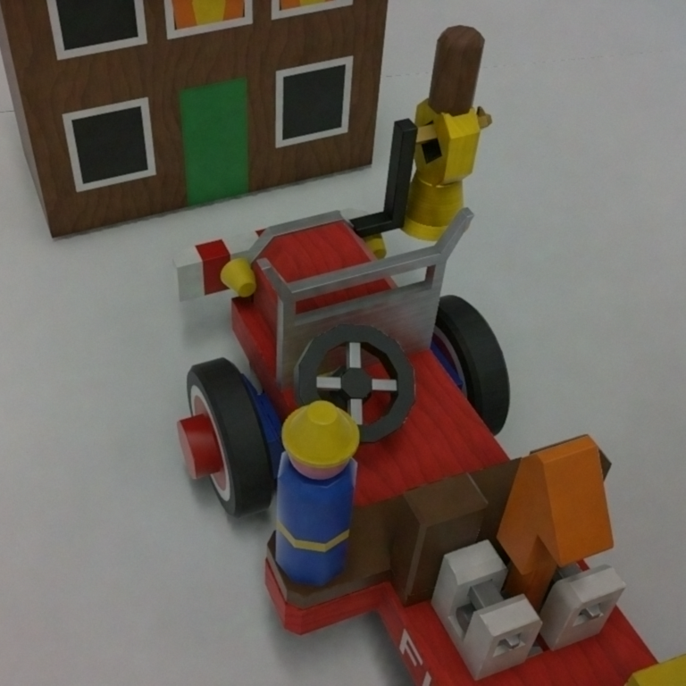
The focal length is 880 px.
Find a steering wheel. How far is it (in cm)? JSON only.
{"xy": [338, 385], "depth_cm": 21.9}
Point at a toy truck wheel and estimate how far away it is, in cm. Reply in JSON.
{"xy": [240, 421], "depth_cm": 24.4}
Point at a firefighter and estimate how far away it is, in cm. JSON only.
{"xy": [299, 533], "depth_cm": 18.8}
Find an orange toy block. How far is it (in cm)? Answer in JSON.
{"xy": [546, 511], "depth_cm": 16.4}
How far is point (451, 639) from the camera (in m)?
0.198
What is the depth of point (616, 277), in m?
0.349
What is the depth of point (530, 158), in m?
0.409
